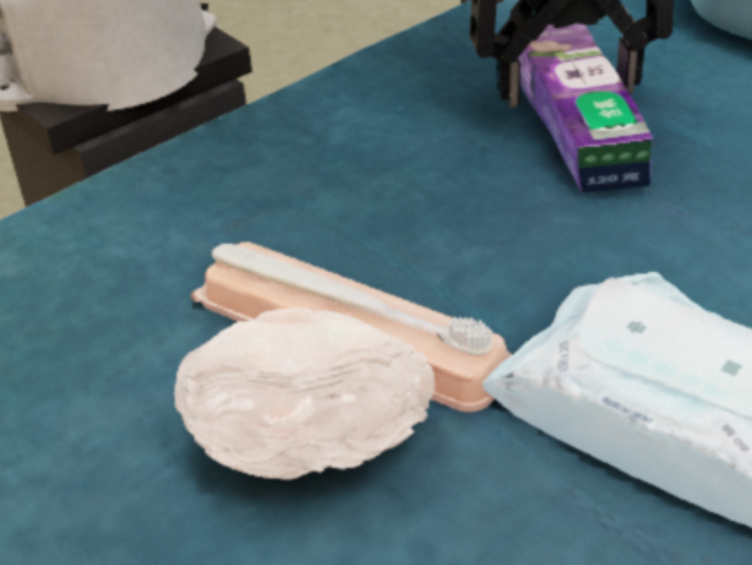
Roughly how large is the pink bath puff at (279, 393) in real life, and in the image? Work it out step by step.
Real size: about 12.7 cm
Edges: (174, 393), (434, 393)
Apparent size = 434 - 174 = 260 px
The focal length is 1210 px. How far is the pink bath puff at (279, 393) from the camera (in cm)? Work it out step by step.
Depth = focal length * real size / apparent size = 1210 * 12.7 / 260 = 59.1 cm
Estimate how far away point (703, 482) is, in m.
0.596
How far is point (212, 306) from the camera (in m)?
0.723
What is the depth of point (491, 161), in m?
0.860
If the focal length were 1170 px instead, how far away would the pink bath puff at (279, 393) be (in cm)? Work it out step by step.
Depth = focal length * real size / apparent size = 1170 * 12.7 / 260 = 57.1 cm
